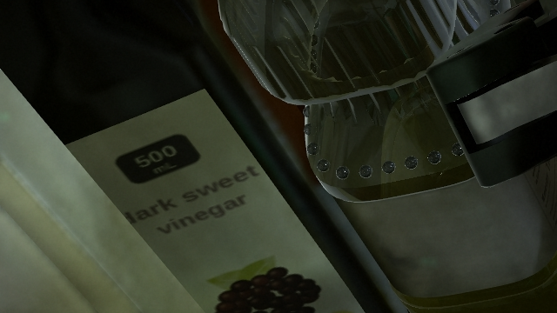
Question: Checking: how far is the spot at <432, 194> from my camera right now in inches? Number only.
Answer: 21.8

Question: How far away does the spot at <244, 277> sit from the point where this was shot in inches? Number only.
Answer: 22.5

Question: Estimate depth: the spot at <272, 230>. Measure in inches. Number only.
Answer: 21.9

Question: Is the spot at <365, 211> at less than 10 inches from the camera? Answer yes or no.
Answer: no

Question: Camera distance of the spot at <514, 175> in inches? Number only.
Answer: 15.7

